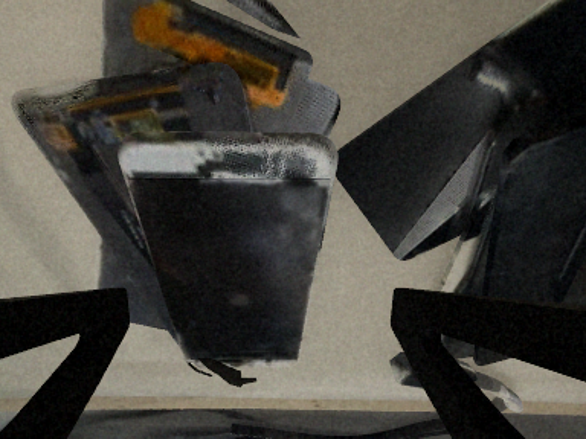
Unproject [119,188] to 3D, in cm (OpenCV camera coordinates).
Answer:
(-6.7, -1.2, 8.1)

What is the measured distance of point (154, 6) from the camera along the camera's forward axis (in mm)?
61

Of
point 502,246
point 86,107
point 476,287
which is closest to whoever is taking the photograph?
point 86,107

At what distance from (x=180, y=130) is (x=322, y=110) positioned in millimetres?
50

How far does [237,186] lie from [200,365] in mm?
138

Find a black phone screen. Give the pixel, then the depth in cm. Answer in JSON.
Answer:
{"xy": [261, 258], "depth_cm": 10.6}

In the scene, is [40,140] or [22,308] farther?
[40,140]

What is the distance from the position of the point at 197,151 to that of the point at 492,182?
4.68 inches

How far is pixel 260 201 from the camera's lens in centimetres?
9.0

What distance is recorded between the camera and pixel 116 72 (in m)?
0.067

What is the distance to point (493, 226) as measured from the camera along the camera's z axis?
11.5cm

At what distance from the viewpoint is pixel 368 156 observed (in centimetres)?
9.8

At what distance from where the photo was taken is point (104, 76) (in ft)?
0.219

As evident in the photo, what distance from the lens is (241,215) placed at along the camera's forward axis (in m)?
0.093

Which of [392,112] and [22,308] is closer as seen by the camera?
[22,308]

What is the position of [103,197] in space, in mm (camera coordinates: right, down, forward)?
(-75, -9, 82)

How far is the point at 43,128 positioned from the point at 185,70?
2.03 inches

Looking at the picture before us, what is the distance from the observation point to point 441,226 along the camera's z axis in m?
0.122
